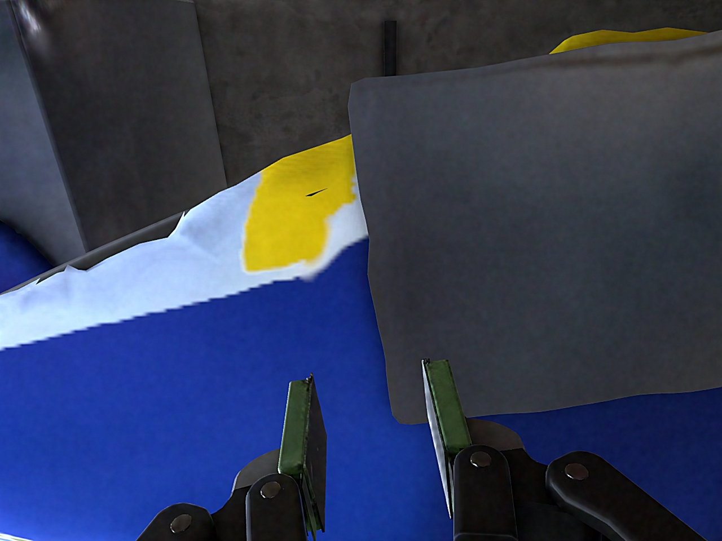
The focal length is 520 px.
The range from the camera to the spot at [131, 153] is 21.6 in.
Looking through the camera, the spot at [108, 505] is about 10.2 in away.
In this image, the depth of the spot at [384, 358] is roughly 9.0 in.
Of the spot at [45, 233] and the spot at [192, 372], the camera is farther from the spot at [45, 233].
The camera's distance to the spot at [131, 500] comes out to 10.2 in.
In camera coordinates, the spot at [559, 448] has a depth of 10.0 in.
